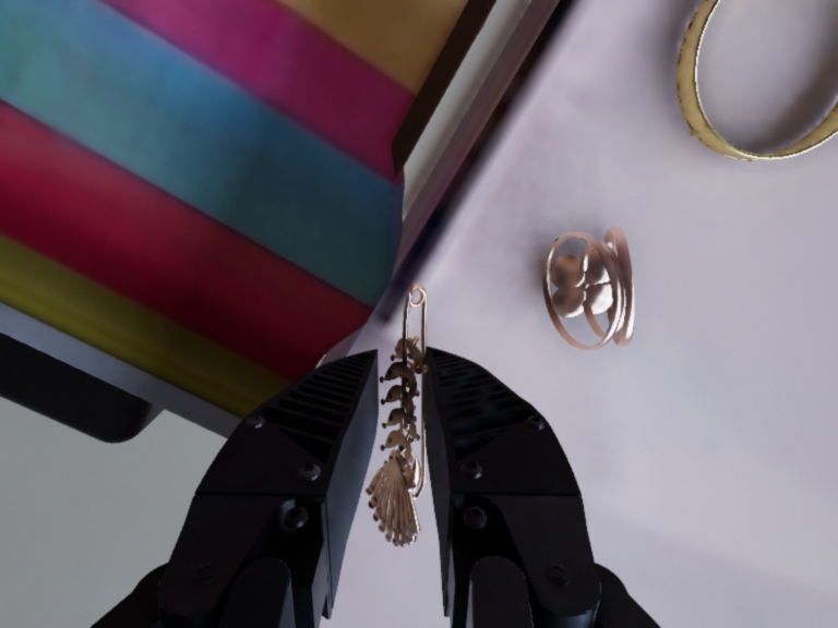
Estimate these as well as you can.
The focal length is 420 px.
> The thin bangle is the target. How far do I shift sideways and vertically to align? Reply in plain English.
Aiming the tool tip at the thin bangle without moving forward requires 96 mm right and 89 mm up.
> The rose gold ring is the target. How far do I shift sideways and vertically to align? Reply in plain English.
Aiming the tool tip at the rose gold ring without moving forward requires 68 mm right and 26 mm up.
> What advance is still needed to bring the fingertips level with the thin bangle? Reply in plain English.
Moving straight along its axis, the tool tip reaches the level of the thin bangle after 43 mm.
